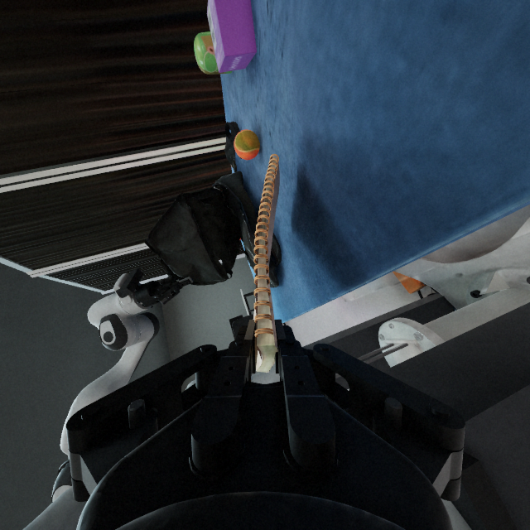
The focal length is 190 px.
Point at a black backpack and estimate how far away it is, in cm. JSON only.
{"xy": [193, 253], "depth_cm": 54.5}
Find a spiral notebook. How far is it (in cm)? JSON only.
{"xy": [263, 297], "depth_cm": 11.8}
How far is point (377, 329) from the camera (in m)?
0.662
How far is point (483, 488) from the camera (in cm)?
12.1
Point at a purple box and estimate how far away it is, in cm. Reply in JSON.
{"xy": [228, 38], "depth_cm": 23.8}
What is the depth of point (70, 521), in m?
0.181
